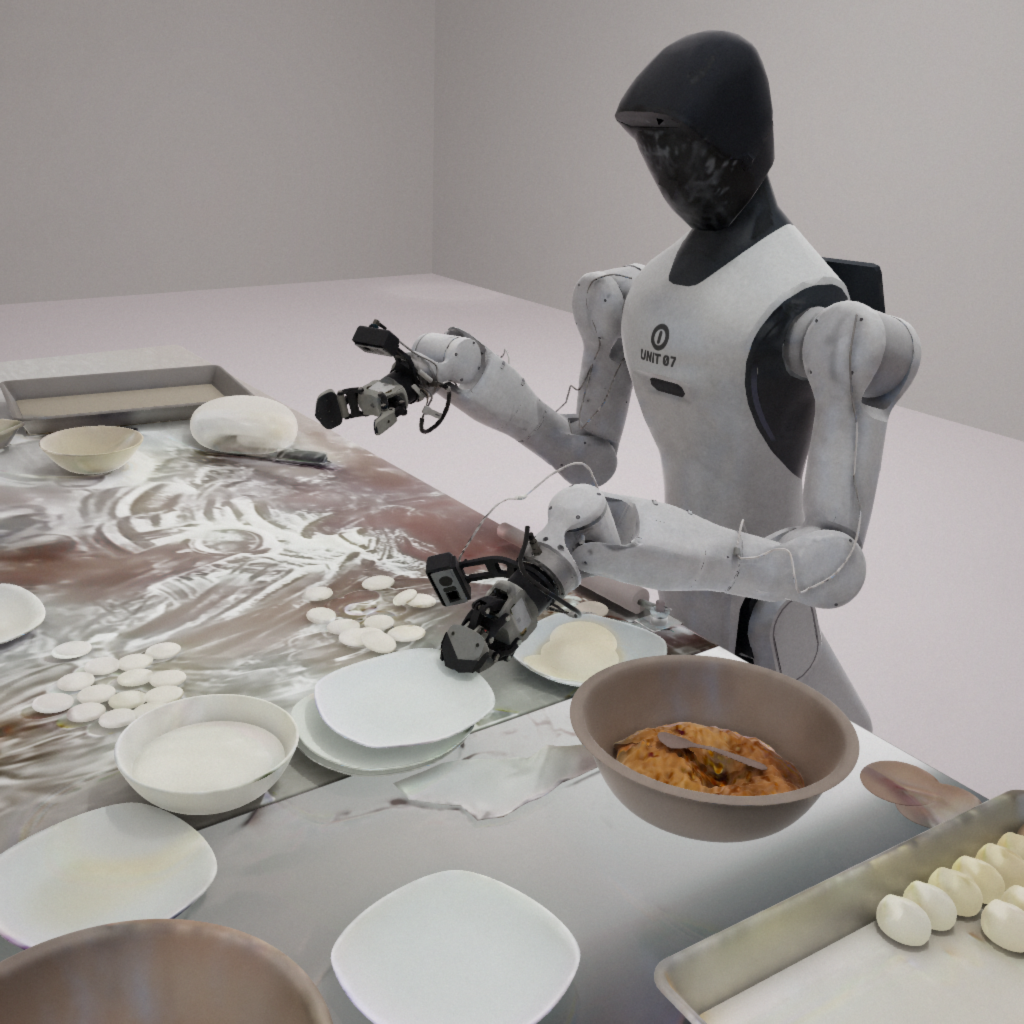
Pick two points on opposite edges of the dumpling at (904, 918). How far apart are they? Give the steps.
Real size ≈ 3.7 cm
Edge pixels: (894, 939), (913, 902)
Size in pixels = √((913 - 894)² + (939 - 902)²) = 42 px
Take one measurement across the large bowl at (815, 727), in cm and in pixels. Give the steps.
Real size ≈ 27.0 cm
Edge pixels: (572, 726), (850, 772)
Size in pixels = √((850 - 572)² + (772 - 726)²) = 282 px
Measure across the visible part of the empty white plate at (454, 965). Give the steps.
Real size ≈ 20.3 cm
Edge pixels: (333, 947), (579, 947)
Size in pixels = 579 - 333 = 246 px
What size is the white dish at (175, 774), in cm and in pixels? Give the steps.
Real size ≈ 17.5 cm
Edge pixels: (114, 754), (293, 754)
Size in pixels = 293 - 114 = 179 px
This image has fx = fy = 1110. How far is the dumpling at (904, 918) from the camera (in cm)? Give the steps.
Distance = focal length · real size / size in pixels = 1110 · 3.7 / 42 = 97.8 cm
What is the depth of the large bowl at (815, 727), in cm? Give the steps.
Distance = focal length · real size / size in pixels = 1110 · 27.0 / 282 = 106.3 cm
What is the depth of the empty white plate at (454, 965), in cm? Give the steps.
Distance = focal length · real size / size in pixels = 1110 · 20.3 / 246 = 91.6 cm
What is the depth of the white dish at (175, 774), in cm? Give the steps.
Distance = focal length · real size / size in pixels = 1110 · 17.5 / 179 = 108.5 cm
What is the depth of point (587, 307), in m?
1.788
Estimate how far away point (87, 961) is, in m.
0.819
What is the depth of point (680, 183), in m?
1.487
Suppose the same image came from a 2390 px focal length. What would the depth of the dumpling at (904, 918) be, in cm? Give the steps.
Distance = focal length · real size / size in pixels = 2390 · 3.7 / 42 = 210.5 cm
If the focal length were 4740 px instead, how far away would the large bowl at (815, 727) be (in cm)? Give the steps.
Distance = focal length · real size / size in pixels = 4740 · 27.0 / 282 = 453.8 cm
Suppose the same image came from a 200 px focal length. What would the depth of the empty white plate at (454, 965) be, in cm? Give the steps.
Distance = focal length · real size / size in pixels = 200 · 20.3 / 246 = 16.5 cm
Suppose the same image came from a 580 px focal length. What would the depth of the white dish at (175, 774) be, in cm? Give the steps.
Distance = focal length · real size / size in pixels = 580 · 17.5 / 179 = 56.7 cm
